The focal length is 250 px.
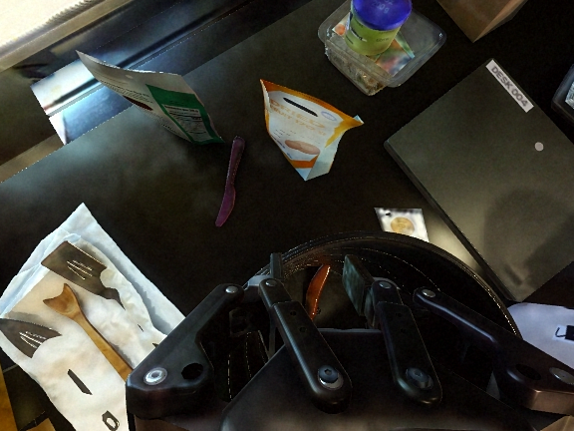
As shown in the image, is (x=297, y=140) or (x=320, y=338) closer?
(x=320, y=338)

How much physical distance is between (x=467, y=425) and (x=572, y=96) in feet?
2.33

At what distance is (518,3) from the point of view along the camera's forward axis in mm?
495

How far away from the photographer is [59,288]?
0.43m

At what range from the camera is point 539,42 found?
55.1 cm

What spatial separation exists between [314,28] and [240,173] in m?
0.34

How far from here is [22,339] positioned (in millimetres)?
415

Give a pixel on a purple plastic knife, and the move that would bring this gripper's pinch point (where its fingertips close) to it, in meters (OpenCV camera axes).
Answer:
(239, 147), offset (-0.109, -0.166, 0.317)

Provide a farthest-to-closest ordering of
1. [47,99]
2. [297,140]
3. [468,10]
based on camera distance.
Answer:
1. [47,99]
2. [468,10]
3. [297,140]

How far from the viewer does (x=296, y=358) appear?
0.08 metres

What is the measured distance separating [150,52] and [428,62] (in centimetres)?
83.8

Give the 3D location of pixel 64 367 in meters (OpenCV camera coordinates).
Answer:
(-0.380, 0.259, 0.425)

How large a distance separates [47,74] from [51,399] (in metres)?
1.04

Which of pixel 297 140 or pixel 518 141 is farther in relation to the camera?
pixel 518 141

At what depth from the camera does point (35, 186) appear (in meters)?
0.47

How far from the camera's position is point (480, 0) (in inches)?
18.86

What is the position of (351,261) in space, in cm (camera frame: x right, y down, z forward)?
(4.0, 2.9, 15.9)

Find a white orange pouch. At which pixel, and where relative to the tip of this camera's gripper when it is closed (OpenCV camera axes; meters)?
(302,115), offset (0.004, -0.175, 0.185)

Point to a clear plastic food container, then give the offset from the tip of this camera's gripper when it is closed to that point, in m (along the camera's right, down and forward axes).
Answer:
(365, 86), offset (0.136, -0.288, 0.331)

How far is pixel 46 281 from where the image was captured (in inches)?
16.45

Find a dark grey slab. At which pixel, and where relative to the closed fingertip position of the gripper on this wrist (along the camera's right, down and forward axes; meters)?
(546, 214), offset (0.467, -0.037, 0.314)
